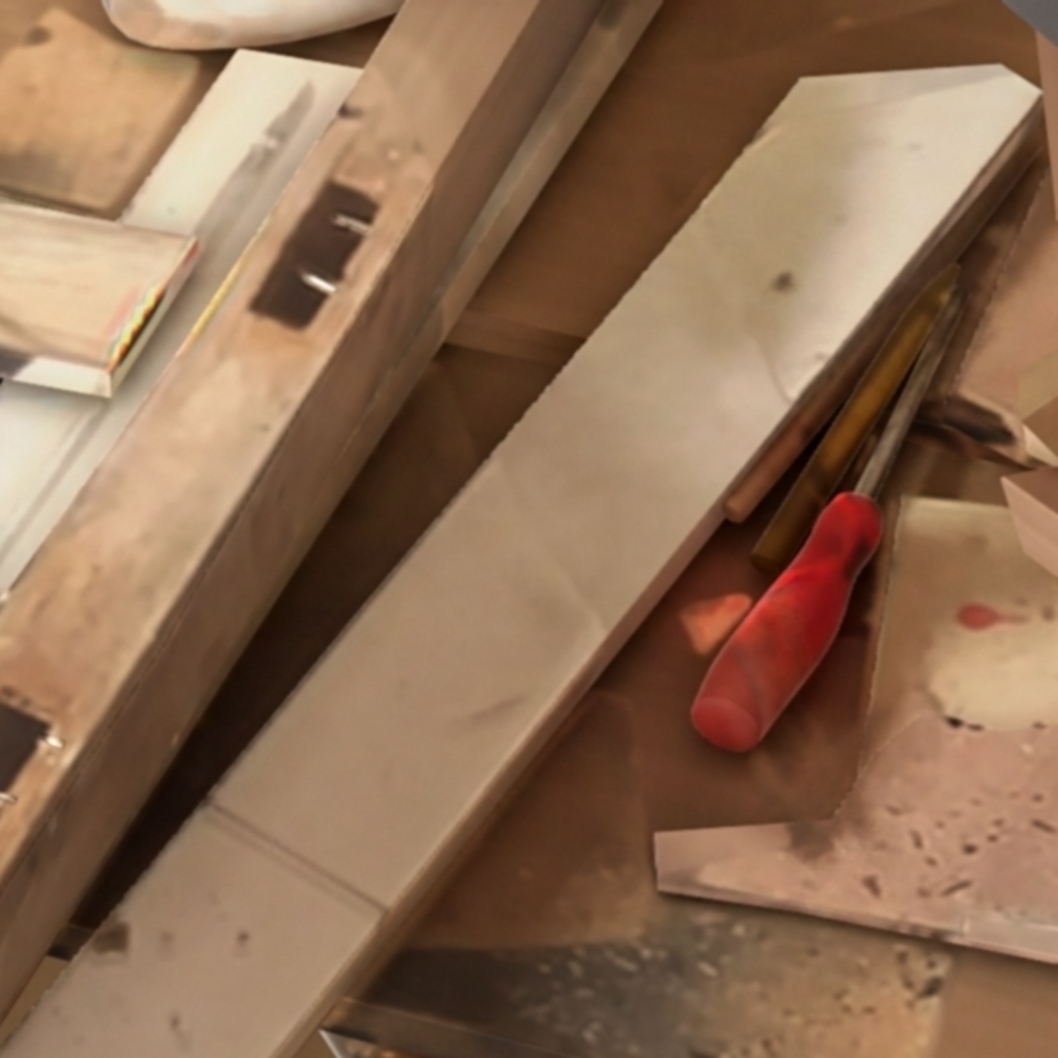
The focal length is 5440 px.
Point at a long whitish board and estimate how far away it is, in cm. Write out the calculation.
Position in the image: (651, 406)
Edge pixels: (380, 586), (557, 727)
Apparent size = sqrt((557 - 380)^2 + (727 - 586)^2) = 226 px
Real size: about 5.8 cm
Distance from the camera = focal length * real size / apparent size = 5440 * 5.8 / 226 = 139.6 cm
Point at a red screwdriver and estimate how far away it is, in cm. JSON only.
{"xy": [802, 612], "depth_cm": 135.4}
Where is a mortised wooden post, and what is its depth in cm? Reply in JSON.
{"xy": [65, 690], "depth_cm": 128.4}
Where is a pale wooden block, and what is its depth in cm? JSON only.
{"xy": [21, 284], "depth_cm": 139.4}
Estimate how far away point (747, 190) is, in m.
1.434
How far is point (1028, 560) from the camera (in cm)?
138.7
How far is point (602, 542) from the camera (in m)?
1.370
